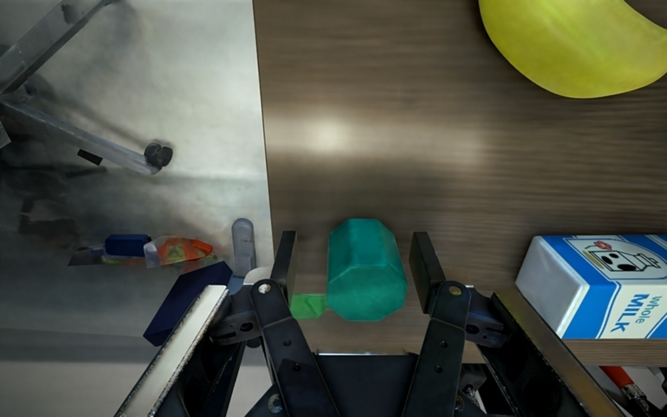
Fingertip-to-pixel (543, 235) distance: 11.0 centimetres.
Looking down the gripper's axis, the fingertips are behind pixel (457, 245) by 0.7 centimetres.
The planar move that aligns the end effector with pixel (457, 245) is 6.3 centimetres to the right and 0.9 centimetres down.
